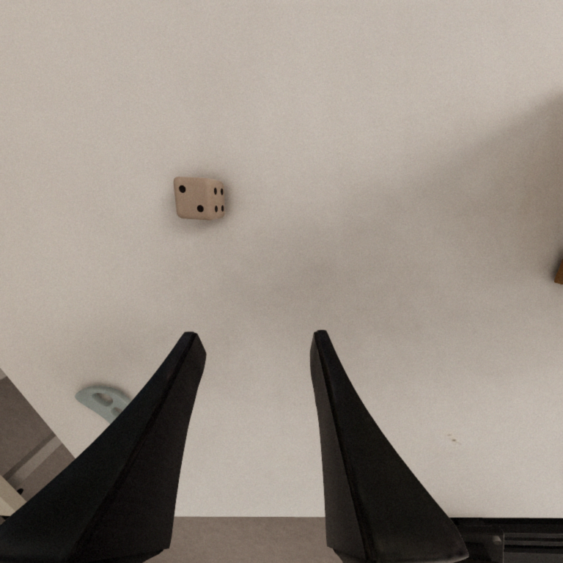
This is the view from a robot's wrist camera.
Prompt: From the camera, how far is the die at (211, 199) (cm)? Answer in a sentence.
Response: The depth is 16.3 cm.

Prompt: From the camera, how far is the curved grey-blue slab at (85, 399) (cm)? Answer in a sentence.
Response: The depth is 29.5 cm.

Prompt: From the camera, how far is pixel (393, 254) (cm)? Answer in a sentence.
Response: The depth is 18.6 cm.

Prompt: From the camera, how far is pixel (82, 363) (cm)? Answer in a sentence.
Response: The depth is 28.3 cm.

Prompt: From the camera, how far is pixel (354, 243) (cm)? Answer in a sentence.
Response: The depth is 18.8 cm.

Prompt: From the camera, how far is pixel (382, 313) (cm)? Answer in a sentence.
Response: The depth is 20.6 cm.

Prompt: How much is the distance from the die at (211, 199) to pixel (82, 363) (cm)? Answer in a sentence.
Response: That's roughly 28.9 cm.

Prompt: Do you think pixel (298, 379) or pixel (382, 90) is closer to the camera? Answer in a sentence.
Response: It's pixel (382, 90).

